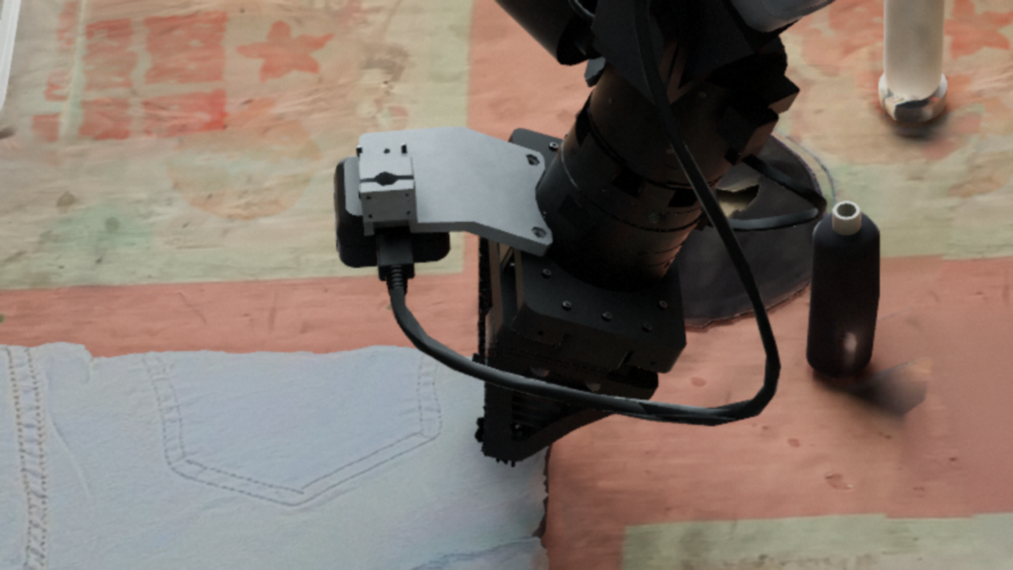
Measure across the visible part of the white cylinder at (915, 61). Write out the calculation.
Physical size ≈ 2.5 cm
Opposite edges: (883, 61), (943, 61)
Size in the image = 943 − 883 = 60 px
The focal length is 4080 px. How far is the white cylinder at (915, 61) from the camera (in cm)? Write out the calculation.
Depth = focal length × physical size / size in the image = 4080 × 2.5 / 60 = 170.0 cm
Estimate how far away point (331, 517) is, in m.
1.573
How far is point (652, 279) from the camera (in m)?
1.509
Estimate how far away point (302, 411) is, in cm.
161.4
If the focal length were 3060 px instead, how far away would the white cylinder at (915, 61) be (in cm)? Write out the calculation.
Depth = focal length × physical size / size in the image = 3060 × 2.5 / 60 = 127.5 cm
